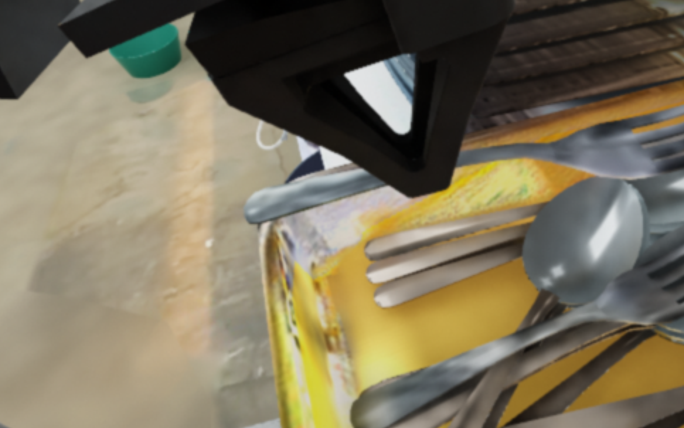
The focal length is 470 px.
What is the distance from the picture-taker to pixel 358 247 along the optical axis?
0.262 metres

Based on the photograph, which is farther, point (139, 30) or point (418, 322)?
point (418, 322)

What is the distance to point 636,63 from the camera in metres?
0.251

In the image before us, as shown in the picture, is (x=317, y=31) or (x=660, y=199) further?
(x=660, y=199)

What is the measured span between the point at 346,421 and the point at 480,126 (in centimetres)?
16.7

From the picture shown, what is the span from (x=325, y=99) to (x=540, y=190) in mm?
182

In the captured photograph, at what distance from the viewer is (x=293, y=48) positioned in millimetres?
95

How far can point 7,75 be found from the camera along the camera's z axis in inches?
4.37

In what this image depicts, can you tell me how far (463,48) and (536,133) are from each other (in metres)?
0.163

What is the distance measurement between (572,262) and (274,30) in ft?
0.606

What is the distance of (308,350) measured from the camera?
0.194 meters

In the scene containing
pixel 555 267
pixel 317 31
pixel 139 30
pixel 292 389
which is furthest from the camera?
pixel 555 267

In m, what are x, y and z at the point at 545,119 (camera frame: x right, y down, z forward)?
(0.108, -0.050, 0.243)

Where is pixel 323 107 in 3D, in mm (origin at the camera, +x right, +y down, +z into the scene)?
(-5, -28, 121)

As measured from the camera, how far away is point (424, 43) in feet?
0.246

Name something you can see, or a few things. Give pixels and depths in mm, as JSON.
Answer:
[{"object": "fork", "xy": [612, 145], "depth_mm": 150}, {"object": "spoon", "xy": [581, 233], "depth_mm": 223}]

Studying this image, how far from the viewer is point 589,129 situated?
155mm

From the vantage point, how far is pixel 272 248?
21.4 cm
